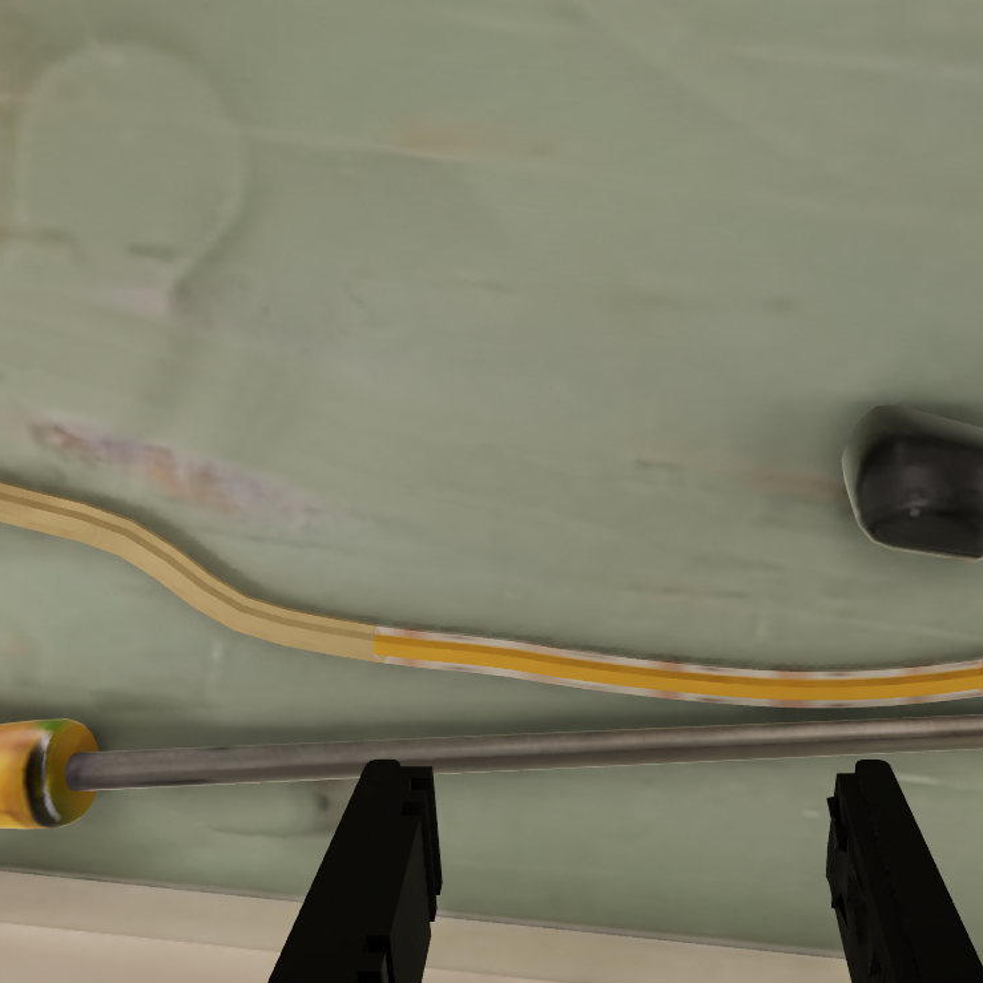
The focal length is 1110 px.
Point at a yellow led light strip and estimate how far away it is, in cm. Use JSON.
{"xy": [915, 679], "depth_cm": 20.7}
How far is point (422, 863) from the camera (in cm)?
11.3
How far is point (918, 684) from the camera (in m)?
0.206
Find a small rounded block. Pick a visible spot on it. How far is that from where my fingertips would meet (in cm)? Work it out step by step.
Where the fingertips would meet: at (627, 822), depth ≈ 12.3 cm
Small rounded block: at (906, 454), depth ≈ 17.7 cm
Ahead = object depth - fingertip depth = 17.7 - 12.3 = 5.4 cm
Right of the fingertips ≈ 4.4 cm
Down from the fingertips ≈ -4.4 cm
Distance = sqrt(ahead^2 + right^2 + down^2) = sqrt(5.4^2 + 4.4^2 + (-4.4)^2) = 8.2 cm
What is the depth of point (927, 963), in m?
0.095
